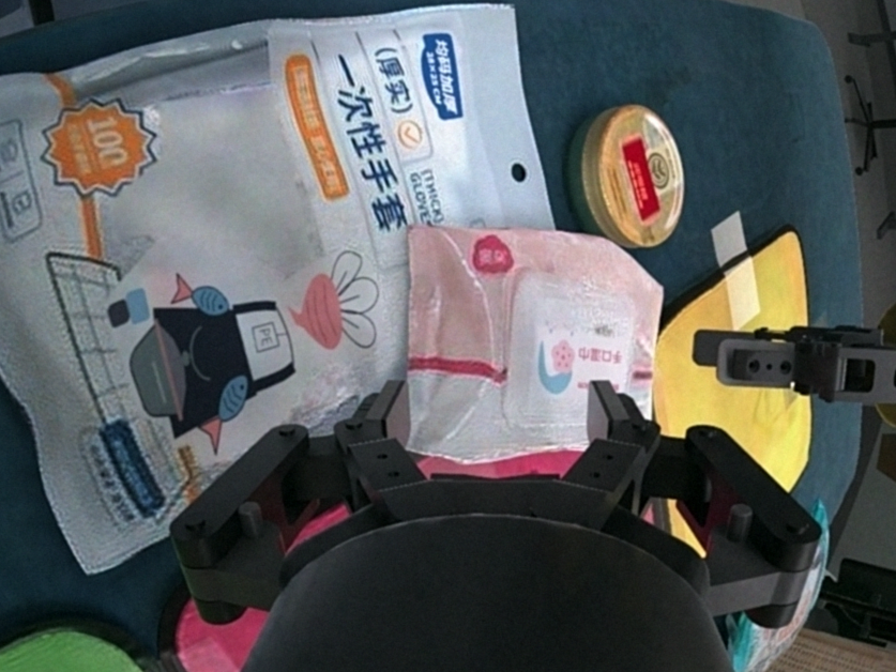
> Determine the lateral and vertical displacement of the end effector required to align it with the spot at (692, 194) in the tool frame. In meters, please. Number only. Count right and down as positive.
[+0.132, -0.073]
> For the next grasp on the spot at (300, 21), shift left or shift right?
left
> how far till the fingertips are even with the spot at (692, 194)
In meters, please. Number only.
0.194
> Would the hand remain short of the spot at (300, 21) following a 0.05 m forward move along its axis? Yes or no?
no
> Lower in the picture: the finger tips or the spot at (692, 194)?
the finger tips
